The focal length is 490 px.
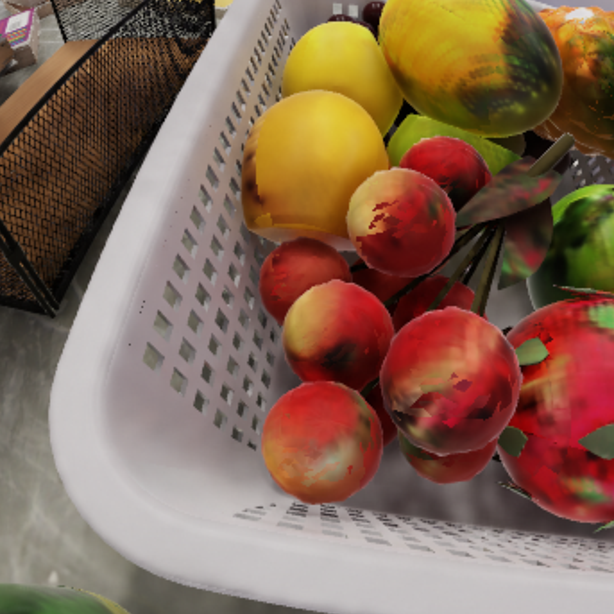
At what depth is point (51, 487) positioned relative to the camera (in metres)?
0.19

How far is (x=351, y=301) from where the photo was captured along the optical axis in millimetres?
152

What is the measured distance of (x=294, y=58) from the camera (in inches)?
8.91

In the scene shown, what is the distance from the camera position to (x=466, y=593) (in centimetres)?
8.5

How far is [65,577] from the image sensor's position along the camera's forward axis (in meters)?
0.17

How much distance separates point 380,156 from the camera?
7.40 inches

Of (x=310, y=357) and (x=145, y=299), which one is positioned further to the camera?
(x=310, y=357)

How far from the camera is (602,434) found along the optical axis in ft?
0.44

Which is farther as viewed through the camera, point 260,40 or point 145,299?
point 260,40

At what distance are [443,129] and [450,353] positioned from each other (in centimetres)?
14.1

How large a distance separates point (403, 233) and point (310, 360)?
49 millimetres

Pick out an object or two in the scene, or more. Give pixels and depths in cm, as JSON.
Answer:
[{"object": "orange pineapple", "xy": [596, 52], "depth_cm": 19.8}, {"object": "red dragon fruit", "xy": [598, 423], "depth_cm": 13.8}, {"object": "wire mesh shelf", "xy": [9, 249], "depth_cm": 19.1}]

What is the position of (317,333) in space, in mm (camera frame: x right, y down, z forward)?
(3, 8, 148)

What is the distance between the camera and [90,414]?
102 mm

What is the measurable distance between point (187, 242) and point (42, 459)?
13.9 centimetres

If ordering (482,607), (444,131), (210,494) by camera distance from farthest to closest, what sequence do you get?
(444,131)
(210,494)
(482,607)

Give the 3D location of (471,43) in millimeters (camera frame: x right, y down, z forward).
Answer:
(72, -114, 184)

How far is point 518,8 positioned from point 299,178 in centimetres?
13.2
